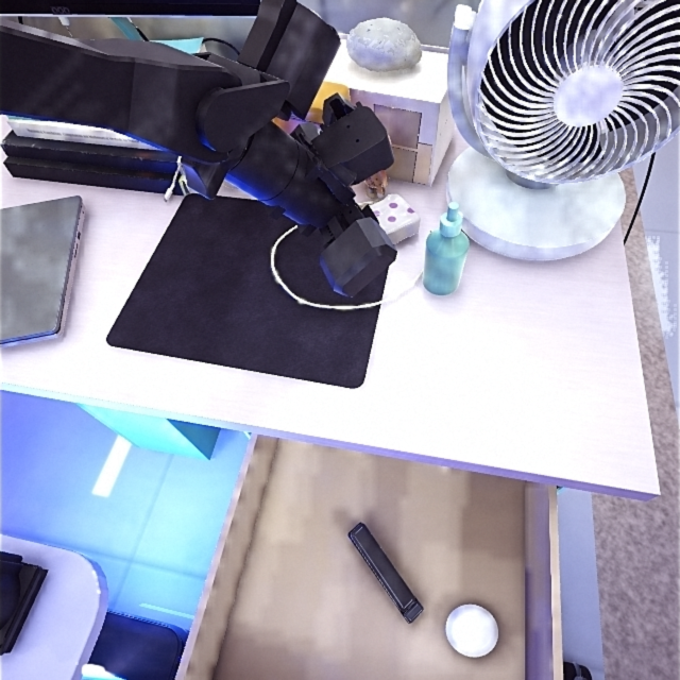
1. Would you say the stapler at (x=397, y=597) lies more than 300 millimeters from where the camera is? True or false?
True
2. What's the camera depth reading for the black book at (x=154, y=157)?
In this image, the depth of the black book at (x=154, y=157) is roughly 628 millimeters.
3. Estimate the distance that separates the black book at (x=154, y=157) and the surface at (x=644, y=174).
A straight line from the black book at (x=154, y=157) to the surface at (x=644, y=174) would be 1721 millimeters long.
4. Please tell me the depth of the white round disc at (x=481, y=629) as seen from the camera.
The camera sees the white round disc at (x=481, y=629) at a depth of 504 millimeters.
5. Tell me if the green bottle at (x=447, y=262) is beyond 810 millimeters from the camera. True or false?
False
6. Please tell me whether the surface at (x=566, y=355) or the black desk mat at (x=199, y=265) is farther from the camera.
Of the surface at (x=566, y=355) and the black desk mat at (x=199, y=265), the one with the larger depth is the black desk mat at (x=199, y=265).
7. Find the distance between the surface at (x=290, y=240) and the camera.
The range from the camera to the surface at (x=290, y=240) is 586 millimeters.
